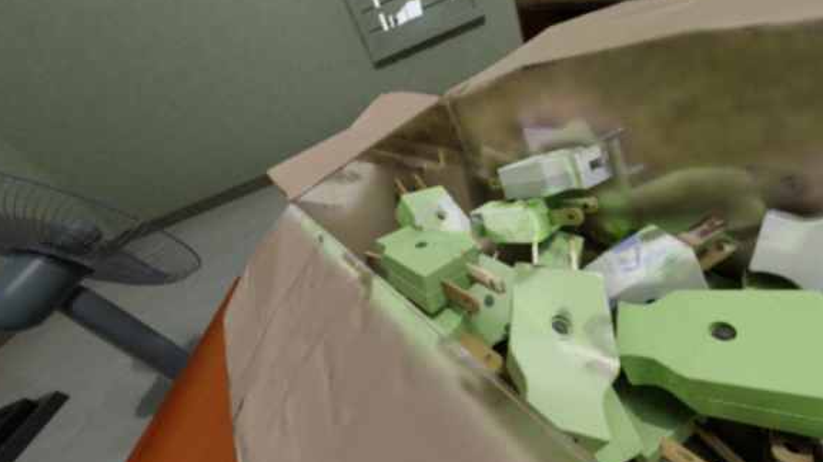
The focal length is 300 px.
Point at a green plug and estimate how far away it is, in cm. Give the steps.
Position in the image: (705, 331)
Opposite edges: (742, 421), (769, 289)
Size in the image = sqrt((769 - 742)**2 + (421 - 289)**2) = 135 px
Real size ~ 3.3 cm
Depth = focal length * real size / size in the image = 300 * 3.3 / 135 = 7.3 cm
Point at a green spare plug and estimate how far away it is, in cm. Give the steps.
Position in the image: (545, 330)
Opposite edges: (509, 340), (617, 348)
Size in the image = sqrt((617 - 509)**2 + (348 - 340)**2) = 108 px
Real size ~ 2.7 cm
Depth = focal length * real size / size in the image = 300 * 2.7 / 108 = 7.5 cm
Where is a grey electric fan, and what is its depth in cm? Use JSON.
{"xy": [22, 285], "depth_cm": 54.7}
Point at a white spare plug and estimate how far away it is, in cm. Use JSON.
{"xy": [608, 264], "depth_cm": 10.6}
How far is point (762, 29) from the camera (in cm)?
7.6
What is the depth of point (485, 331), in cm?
13.3
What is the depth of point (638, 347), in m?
0.08
